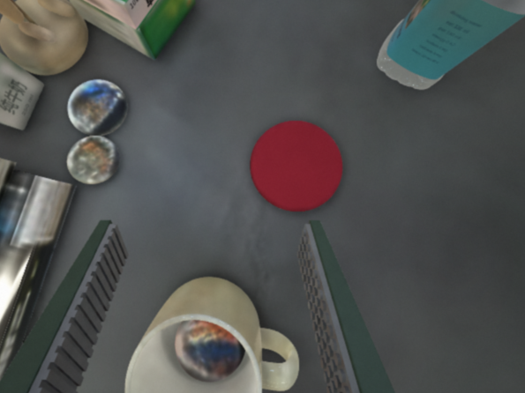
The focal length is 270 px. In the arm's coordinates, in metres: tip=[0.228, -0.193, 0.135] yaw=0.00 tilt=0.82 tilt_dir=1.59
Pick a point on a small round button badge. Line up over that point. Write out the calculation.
Small round button badge: at (103, 108)
Where the gripper would land: (225, 221)
Error right in the picture ~ -0.120 m
Error up in the picture ~ 0.111 m
Picture right, in the arm's axes = (cos(yaw), sin(yaw)) = (cos(0.00), sin(0.00)) = (1.000, 0.000)
Picture up, in the arm's axes = (-sin(yaw), cos(yaw)) = (0.000, 1.000)
Move = error right * picture right + error up * picture up = -0.120 * (1.000, 0.000) + 0.111 * (0.000, 1.000) = (-0.120, 0.111) m
New position = tip + move = (0.228, -0.193) + (-0.120, 0.111) = (0.108, -0.082) m
Length of the move = sqrt((-0.120)**2 + 0.111**2) = 0.163 m
Lined up to begin with (within 0.02 m)? 0.163 >= 0.02, so no
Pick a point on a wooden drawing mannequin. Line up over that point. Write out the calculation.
Wooden drawing mannequin: at (47, 35)
Where the gripper would land: (225, 221)
Error right in the picture ~ -0.168 m
Error up in the picture ~ 0.175 m
Picture right, in the arm's axes = (cos(yaw), sin(yaw)) = (cos(0.00), sin(0.00)) = (1.000, 0.000)
Picture up, in the arm's axes = (-sin(yaw), cos(yaw)) = (0.000, 1.000)
Move = error right * picture right + error up * picture up = -0.168 * (1.000, 0.000) + 0.175 * (0.000, 1.000) = (-0.168, 0.175) m
New position = tip + move = (0.228, -0.193) + (-0.168, 0.175) = (0.060, -0.018) m
Length of the move = sqrt((-0.168)**2 + 0.175**2) = 0.243 m
Lined up to begin with (within 0.02 m)? 0.243 >= 0.02, so no
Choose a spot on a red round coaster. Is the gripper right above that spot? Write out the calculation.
Red round coaster: at (313, 170)
Where the gripper would land: (225, 221)
Error right in the picture ~ 0.084 m
Error up in the picture ~ 0.049 m
Picture right, in the arm's axes = (cos(yaw), sin(yaw)) = (cos(0.00), sin(0.00)) = (1.000, 0.000)
Picture up, in the arm's axes = (-sin(yaw), cos(yaw)) = (0.000, 1.000)
Move = error right * picture right + error up * picture up = 0.084 * (1.000, 0.000) + 0.049 * (0.000, 1.000) = (0.084, 0.049) m
New position = tip + move = (0.228, -0.193) + (0.084, 0.049) = (0.312, -0.144) m
Length of the move = sqrt(0.084**2 + 0.049**2) = 0.097 m
Lined up (within 0.02 m)? 0.097 >= 0.02, so no
